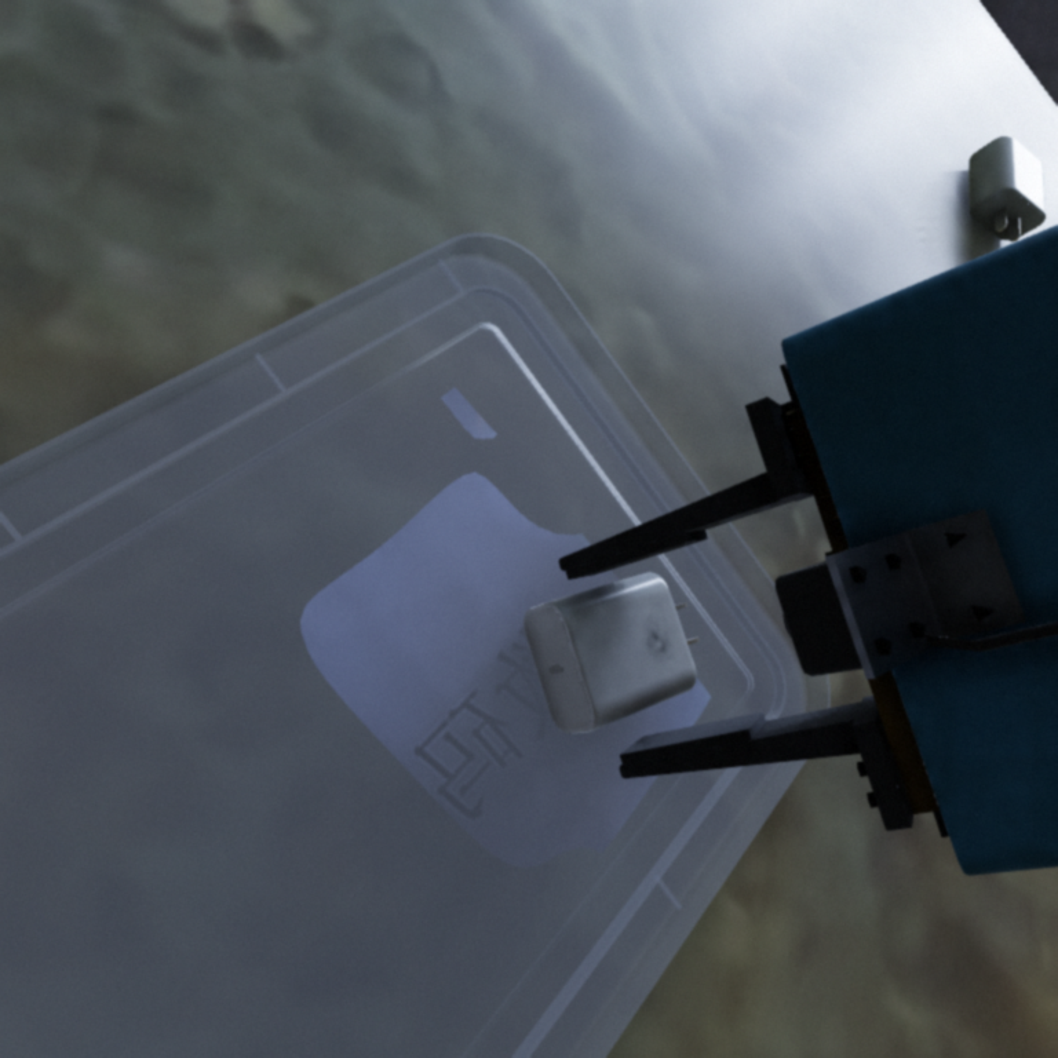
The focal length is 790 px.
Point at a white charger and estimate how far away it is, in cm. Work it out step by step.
Pixel: (633, 671)
Edge pixels: (538, 675), (683, 631)
Span in pixels = sqrt((683 - 538)**2 + (675 - 631)**2) = 152 px
Real span ~ 4.9 cm
Depth = focal length * real span / span in pixels = 790 * 4.9 / 152 = 25.5 cm
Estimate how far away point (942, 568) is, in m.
0.187
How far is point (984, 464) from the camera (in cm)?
18.4
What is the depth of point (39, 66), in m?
0.239
